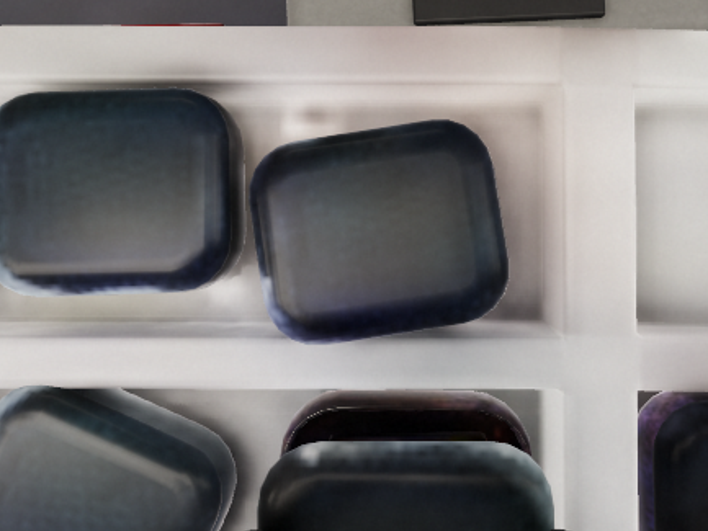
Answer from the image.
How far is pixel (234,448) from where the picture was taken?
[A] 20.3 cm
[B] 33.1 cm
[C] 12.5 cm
C
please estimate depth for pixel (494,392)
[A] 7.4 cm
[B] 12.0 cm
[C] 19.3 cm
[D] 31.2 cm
B
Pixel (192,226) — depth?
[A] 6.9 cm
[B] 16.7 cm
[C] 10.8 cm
C
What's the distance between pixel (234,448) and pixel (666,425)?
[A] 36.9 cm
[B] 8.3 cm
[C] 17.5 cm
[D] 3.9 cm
B
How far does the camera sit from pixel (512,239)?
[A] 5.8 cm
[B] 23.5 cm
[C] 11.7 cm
C
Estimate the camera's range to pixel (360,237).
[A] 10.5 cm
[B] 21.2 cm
A
